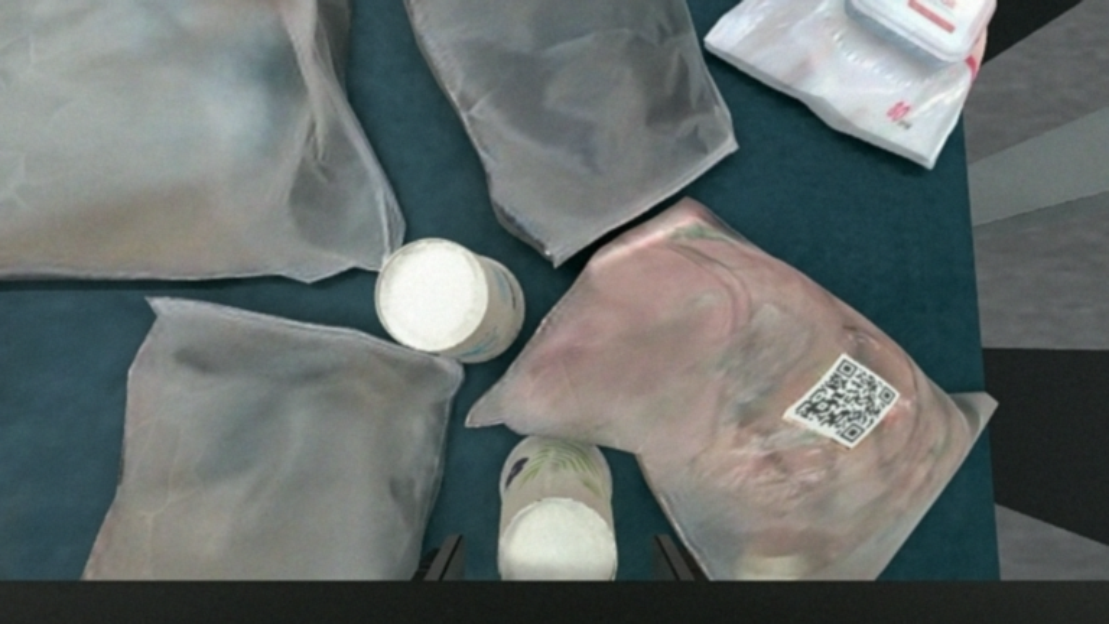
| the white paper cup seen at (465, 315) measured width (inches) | 2.0 |
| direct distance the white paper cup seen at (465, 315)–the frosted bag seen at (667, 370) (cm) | 11.4 |
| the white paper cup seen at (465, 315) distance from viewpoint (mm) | 170 |
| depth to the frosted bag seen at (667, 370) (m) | 0.203 |
